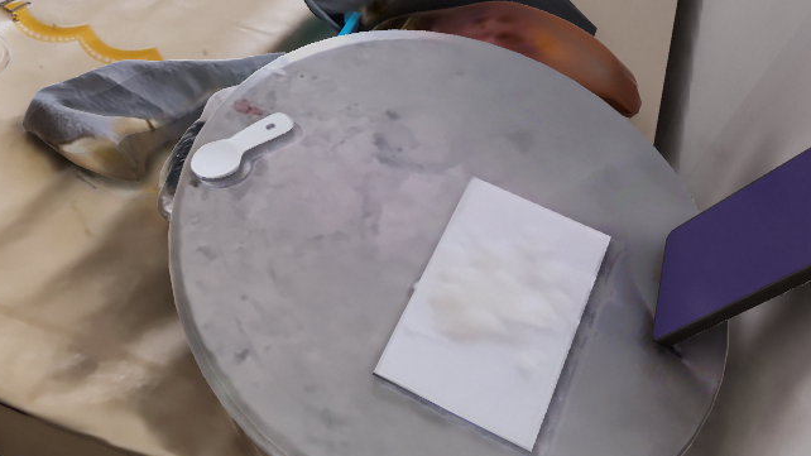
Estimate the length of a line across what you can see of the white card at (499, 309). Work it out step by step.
Real size ~ 9.1 cm
Endpoints: (424, 272), (570, 345)
Size in the image = sqrt((570 - 424)**2 + (345 - 272)**2) = 163 px
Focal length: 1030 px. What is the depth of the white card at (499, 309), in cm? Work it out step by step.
Distance from the camera = focal length * real size / size in the image = 1030 * 9.1 / 163 = 57.5 cm
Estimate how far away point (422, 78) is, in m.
0.691
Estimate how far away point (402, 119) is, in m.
0.666
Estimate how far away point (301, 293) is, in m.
0.576
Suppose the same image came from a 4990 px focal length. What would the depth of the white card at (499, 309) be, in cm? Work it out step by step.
Distance from the camera = focal length * real size / size in the image = 4990 * 9.1 / 163 = 278.6 cm
